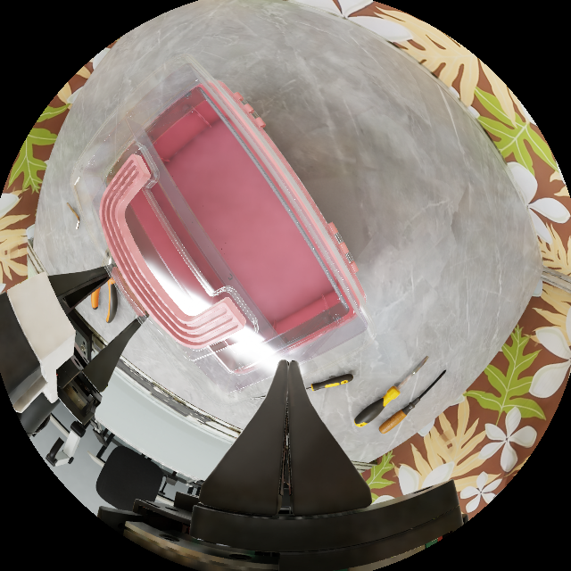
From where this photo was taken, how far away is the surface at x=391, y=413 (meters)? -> 0.318 m
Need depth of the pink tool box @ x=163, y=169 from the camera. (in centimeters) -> 8.8 cm
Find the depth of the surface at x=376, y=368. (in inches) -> 11.0 in
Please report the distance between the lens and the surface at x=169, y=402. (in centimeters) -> 32.8 cm
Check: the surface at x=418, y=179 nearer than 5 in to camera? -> no
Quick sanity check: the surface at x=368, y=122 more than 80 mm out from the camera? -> yes
